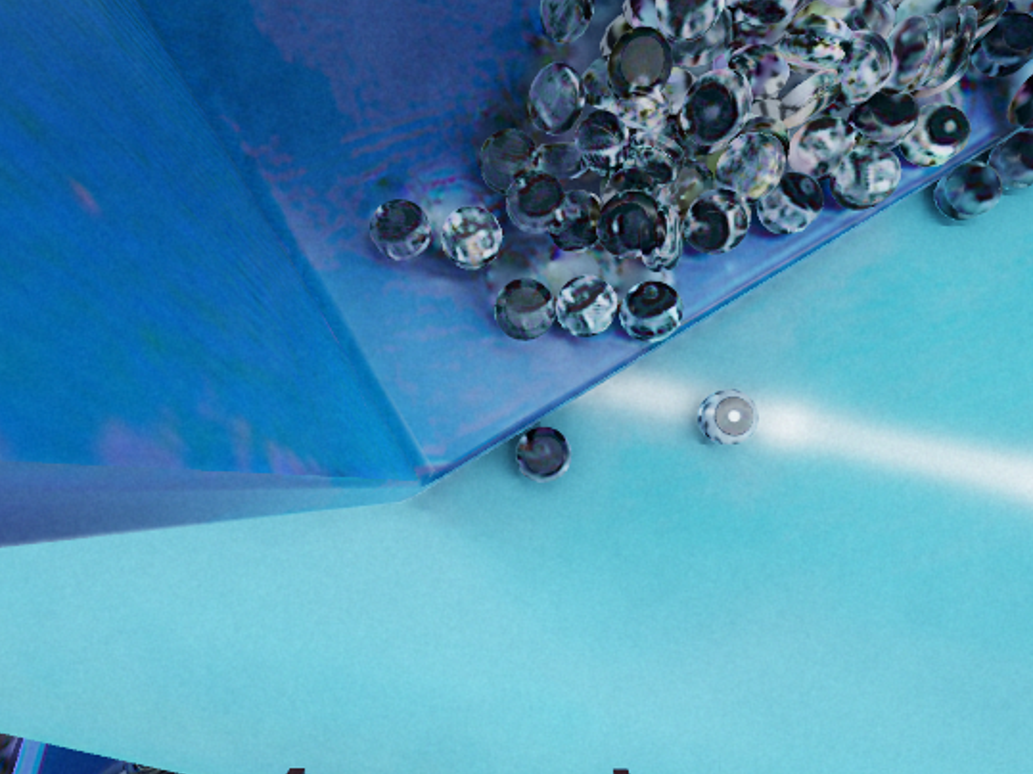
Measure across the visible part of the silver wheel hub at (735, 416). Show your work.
Actual size ≈ 2.3 cm
Opposite edges: (697, 416), (758, 416)
Size in the image = 758 - 697 = 61 px
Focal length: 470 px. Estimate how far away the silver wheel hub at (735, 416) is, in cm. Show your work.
Depth = focal length * actual size / size in the image = 470 * 2.3 / 61 = 17.7 cm
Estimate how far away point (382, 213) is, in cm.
17.7
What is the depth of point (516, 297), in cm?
16.9
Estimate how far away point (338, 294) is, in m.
0.19
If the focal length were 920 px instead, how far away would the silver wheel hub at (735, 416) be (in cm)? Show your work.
Depth = focal length * actual size / size in the image = 920 * 2.3 / 61 = 34.7 cm
